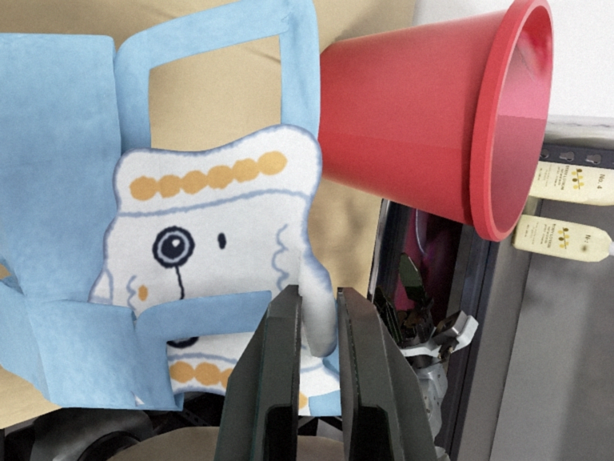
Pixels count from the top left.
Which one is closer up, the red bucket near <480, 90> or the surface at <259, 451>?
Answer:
The surface at <259, 451>
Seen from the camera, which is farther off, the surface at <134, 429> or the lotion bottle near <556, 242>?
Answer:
The lotion bottle near <556, 242>
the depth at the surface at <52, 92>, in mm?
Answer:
~187 millimetres
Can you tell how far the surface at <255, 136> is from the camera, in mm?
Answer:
~180 millimetres
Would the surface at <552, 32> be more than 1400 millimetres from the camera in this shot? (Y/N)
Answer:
N
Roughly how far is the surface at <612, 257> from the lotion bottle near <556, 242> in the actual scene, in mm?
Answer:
~404 millimetres
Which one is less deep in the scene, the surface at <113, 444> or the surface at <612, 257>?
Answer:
The surface at <113, 444>
